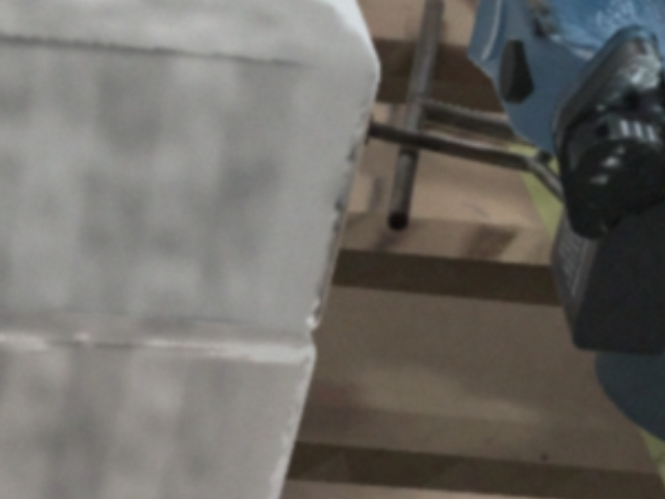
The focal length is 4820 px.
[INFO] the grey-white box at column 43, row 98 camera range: 177 centimetres
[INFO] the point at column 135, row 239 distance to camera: 182 centimetres
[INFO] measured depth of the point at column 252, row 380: 186 centimetres
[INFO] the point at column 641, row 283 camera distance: 203 centimetres
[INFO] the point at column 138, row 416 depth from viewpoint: 185 centimetres
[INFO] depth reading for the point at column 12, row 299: 182 centimetres
